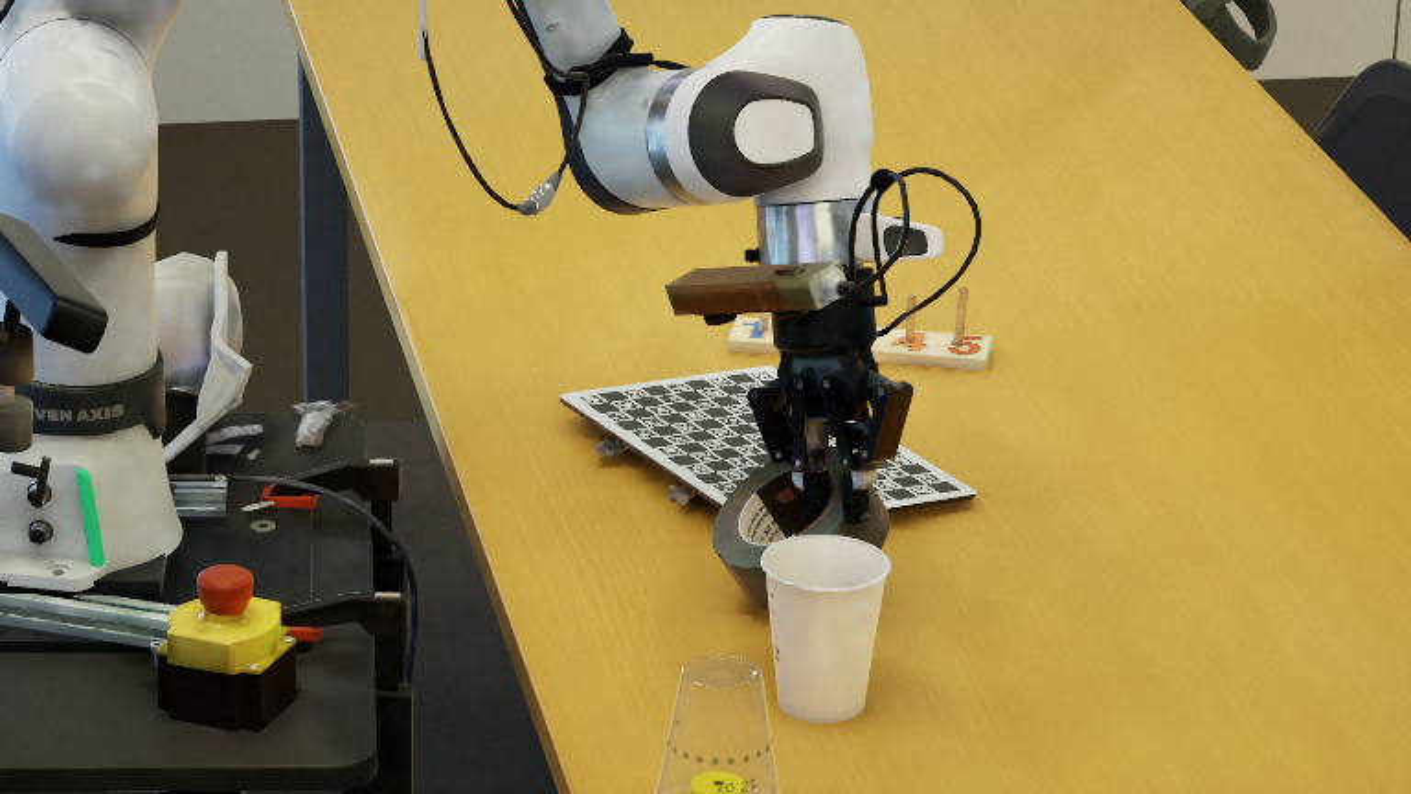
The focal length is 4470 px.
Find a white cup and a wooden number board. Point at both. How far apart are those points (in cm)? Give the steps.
White cup: at (831, 625), depth: about 305.2 cm
Wooden number board: at (972, 355), depth: about 369.0 cm
Offset across the image: about 23.3 cm
Depth offset = 369.0 - 305.2 = 63.8 cm
Total distance = sqrt(offset across the image^2 + depth offset^2) = sqrt(23.3^2 + 63.8^2) = 67.9 cm
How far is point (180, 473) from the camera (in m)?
3.373
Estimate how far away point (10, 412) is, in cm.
269.1
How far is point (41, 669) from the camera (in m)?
3.102
